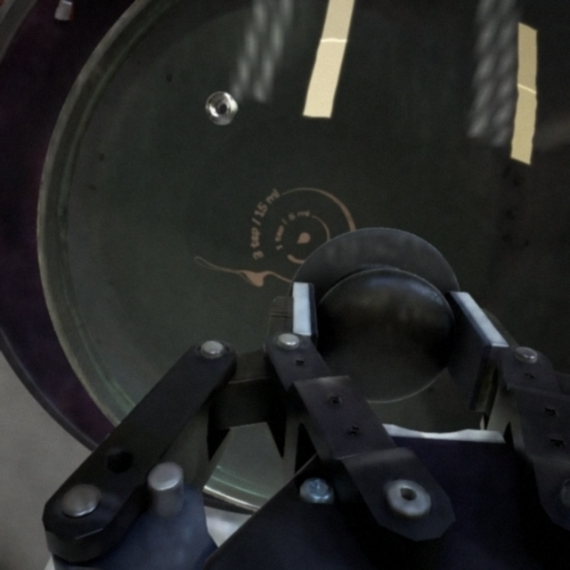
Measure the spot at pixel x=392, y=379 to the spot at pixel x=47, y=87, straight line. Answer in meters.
0.202 meters
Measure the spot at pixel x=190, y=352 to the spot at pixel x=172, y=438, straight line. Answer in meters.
0.029 meters
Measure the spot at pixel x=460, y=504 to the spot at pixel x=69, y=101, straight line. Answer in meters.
0.162 meters
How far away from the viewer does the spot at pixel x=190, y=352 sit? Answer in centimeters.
11.7 centimeters
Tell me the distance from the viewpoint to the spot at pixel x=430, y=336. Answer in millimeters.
147 millimeters
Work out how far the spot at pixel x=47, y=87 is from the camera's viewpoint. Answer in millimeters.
232 millimeters
